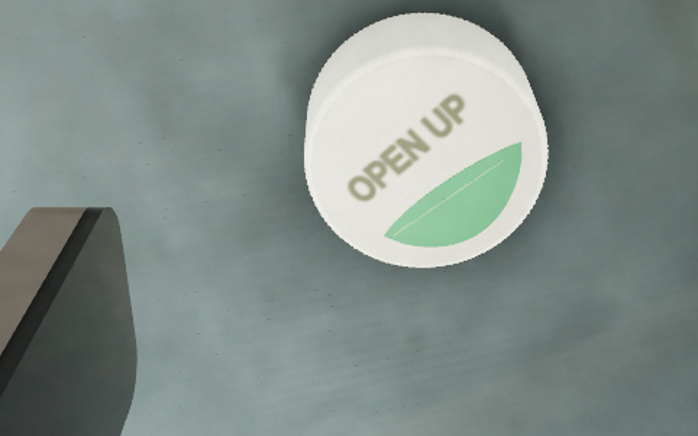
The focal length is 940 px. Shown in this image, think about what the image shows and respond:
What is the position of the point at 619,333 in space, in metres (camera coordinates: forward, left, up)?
(0.145, -0.042, -0.018)

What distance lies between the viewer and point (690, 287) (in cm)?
14.1

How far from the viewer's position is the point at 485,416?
15.3 cm

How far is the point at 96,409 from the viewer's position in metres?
0.08

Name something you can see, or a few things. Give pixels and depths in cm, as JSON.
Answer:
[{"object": "small white cylinder", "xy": [385, 144], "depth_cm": 11.5}]

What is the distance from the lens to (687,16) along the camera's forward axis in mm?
121

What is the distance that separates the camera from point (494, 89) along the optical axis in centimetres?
11.1

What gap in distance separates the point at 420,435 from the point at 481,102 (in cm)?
6.6

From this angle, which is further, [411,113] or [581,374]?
[581,374]

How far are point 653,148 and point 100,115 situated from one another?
0.251 ft

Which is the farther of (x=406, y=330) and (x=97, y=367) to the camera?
(x=406, y=330)

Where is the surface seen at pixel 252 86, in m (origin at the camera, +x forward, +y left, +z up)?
(0.127, 0.013, 0.018)

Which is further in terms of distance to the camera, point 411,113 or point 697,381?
point 697,381

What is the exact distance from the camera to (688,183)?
0.435 feet

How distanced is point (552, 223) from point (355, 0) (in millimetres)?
43

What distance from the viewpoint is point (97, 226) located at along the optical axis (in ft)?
0.27

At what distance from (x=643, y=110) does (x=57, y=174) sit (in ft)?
0.27

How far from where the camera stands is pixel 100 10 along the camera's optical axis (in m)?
0.12
